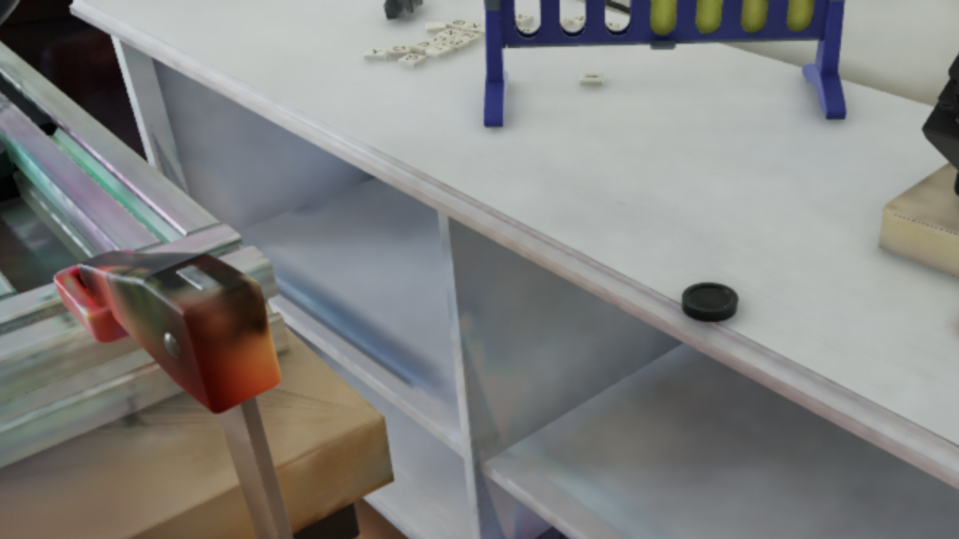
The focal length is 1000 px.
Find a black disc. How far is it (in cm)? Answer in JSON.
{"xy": [722, 296], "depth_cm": 57.1}
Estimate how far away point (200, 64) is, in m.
0.925
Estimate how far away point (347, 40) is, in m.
0.952
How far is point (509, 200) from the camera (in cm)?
68.5
